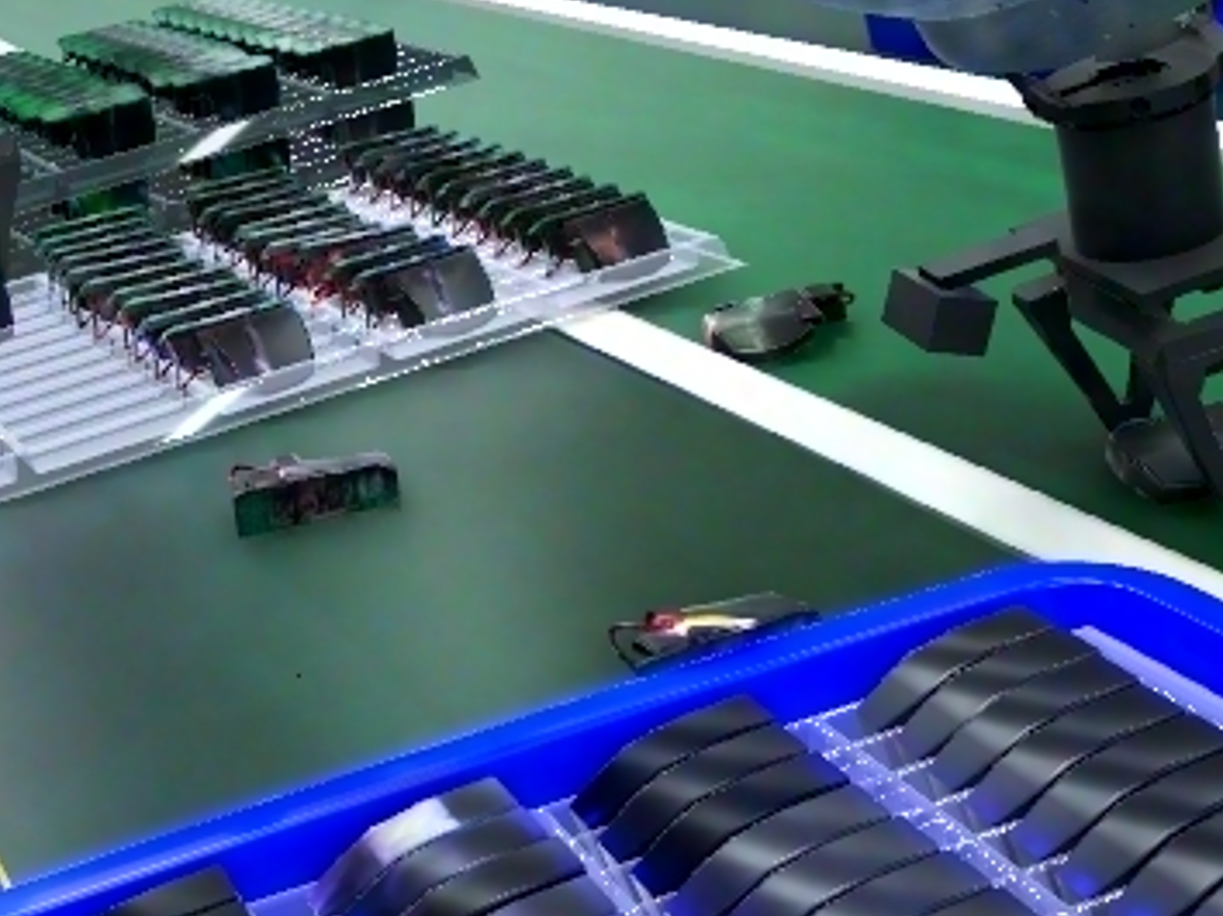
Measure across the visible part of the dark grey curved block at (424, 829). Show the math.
Real size ≈ 6.7 cm
Edges: (308, 901), (500, 783)
Apparent size = sqrt((500 - 308)^2 + (901 - 783)^2) = 225 px
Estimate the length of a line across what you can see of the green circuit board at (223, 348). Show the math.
Real size ≈ 7.4 cm
Edges: (172, 364), (303, 326)
Apparent size = sqrt((303 - 172)^2 + (364 - 326)^2) = 136 px
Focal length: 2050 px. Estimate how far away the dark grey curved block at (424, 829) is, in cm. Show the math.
Distance = focal length * real size / apparent size = 2050 * 6.7 / 225 = 61.0 cm
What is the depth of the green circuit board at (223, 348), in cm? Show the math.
Distance = focal length * real size / apparent size = 2050 * 7.4 / 136 = 111.5 cm
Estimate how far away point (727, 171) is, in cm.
137.6
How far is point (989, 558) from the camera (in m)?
0.80
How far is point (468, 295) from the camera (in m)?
1.11
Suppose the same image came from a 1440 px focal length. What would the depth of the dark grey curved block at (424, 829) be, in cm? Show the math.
Distance = focal length * real size / apparent size = 1440 * 6.7 / 225 = 42.9 cm
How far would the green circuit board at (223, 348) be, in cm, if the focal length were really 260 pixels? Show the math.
Distance = focal length * real size / apparent size = 260 * 7.4 / 136 = 14.1 cm
